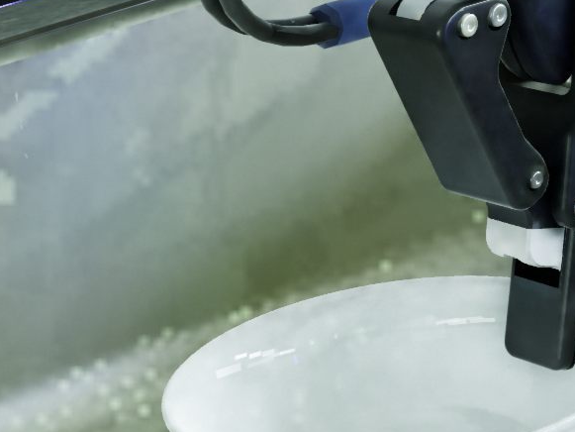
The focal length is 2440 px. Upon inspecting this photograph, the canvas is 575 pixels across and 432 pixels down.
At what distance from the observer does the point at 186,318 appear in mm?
828

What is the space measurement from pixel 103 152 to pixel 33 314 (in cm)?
5.8

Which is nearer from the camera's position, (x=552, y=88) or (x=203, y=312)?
(x=552, y=88)

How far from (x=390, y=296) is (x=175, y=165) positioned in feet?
0.57

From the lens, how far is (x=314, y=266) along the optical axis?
849 millimetres

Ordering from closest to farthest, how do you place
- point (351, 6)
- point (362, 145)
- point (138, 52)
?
point (351, 6)
point (138, 52)
point (362, 145)

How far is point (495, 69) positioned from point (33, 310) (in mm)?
259

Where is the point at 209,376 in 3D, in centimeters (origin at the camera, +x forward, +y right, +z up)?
(62.7, -2.0, -4.1)

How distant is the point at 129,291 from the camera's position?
0.81m

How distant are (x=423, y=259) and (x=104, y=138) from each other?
0.448 feet

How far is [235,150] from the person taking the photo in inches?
32.41

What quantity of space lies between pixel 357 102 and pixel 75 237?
11.3 cm

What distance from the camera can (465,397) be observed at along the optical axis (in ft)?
2.14

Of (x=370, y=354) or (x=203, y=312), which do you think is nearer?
(x=370, y=354)

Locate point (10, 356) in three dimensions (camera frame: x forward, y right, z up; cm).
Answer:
(79.7, -9.1, -4.6)

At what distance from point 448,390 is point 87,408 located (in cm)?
19.2

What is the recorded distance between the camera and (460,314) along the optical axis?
0.65 m

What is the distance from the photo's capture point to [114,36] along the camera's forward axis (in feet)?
2.60

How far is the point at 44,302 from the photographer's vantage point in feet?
2.62

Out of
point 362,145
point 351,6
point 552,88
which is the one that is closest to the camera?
point 552,88

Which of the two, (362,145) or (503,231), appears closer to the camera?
(503,231)

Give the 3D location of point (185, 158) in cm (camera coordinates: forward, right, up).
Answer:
(81.4, -3.4, 1.9)

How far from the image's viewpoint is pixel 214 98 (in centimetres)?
81.5
